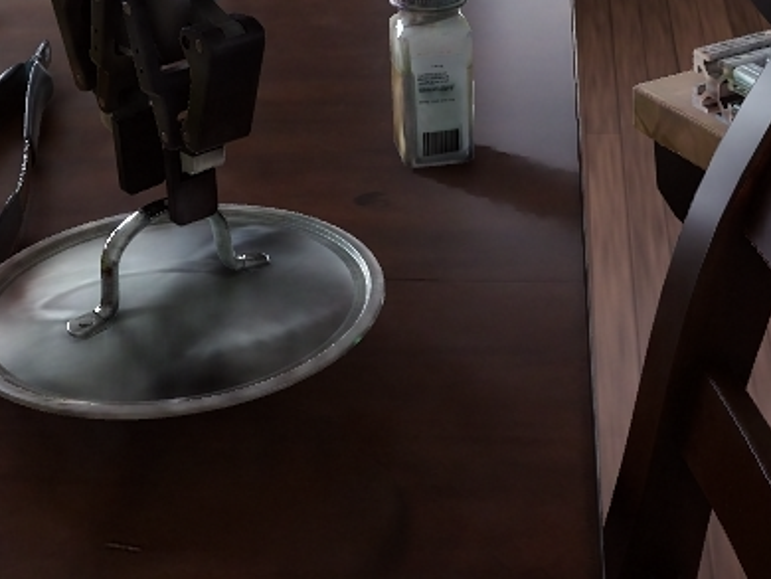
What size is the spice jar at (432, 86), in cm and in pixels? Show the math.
Physical span: about 9.0 cm
Endpoints: (429, 14), (436, 165)
Span in the image = sqrt((436 - 429)^2 + (165 - 14)^2) = 151 px
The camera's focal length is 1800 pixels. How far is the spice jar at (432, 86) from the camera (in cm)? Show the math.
Depth = focal length * physical span / span in the image = 1800 * 9.0 / 151 = 107.3 cm
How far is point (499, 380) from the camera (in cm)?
81.7
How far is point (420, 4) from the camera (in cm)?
99.9
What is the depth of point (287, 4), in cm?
130.7
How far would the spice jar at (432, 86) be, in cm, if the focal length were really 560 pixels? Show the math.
Depth = focal length * physical span / span in the image = 560 * 9.0 / 151 = 33.4 cm
